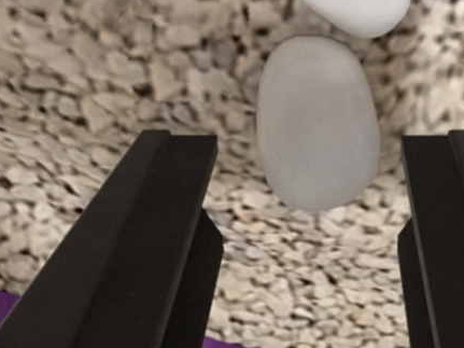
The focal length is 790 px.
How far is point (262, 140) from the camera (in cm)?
13.5
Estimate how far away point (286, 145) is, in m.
0.133
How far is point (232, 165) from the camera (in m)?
0.150
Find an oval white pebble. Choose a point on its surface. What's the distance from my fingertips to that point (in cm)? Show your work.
Where the fingertips would meet: at (309, 197), depth: about 12.7 cm
Oval white pebble: at (328, 95), depth: about 13.0 cm
Forward = object depth - fingertip depth = 13.0 - 12.7 = 0.3 cm
Right of the fingertips: about 0.3 cm
Down from the fingertips: about -1.6 cm
Total distance = sqrt(forward^2 + right^2 + down^2) = sqrt(0.3^2 + 0.3^2 + (-1.6)^2) = 1.7 cm
